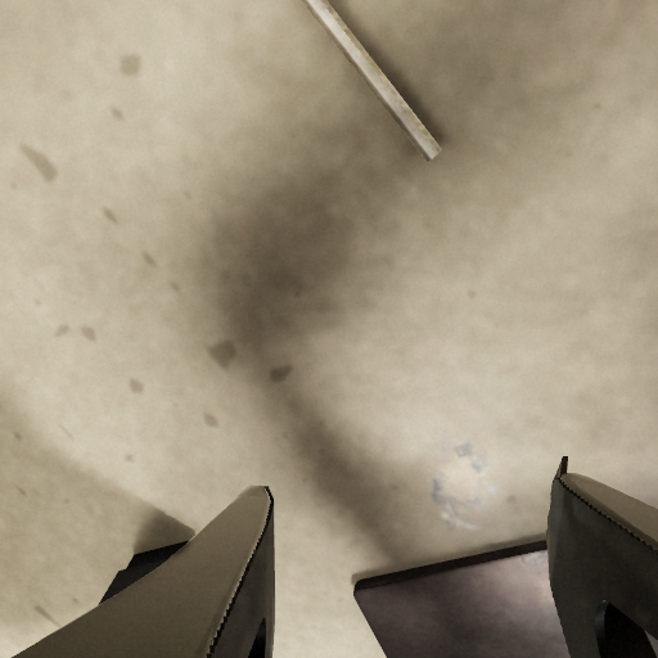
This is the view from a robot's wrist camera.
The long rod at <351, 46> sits 27 cm from the camera.
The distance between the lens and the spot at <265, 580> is 8 cm.
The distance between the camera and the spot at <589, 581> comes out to 9 cm.
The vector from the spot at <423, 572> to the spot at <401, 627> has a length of 4 cm.
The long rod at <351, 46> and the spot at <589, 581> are 23 cm apart.
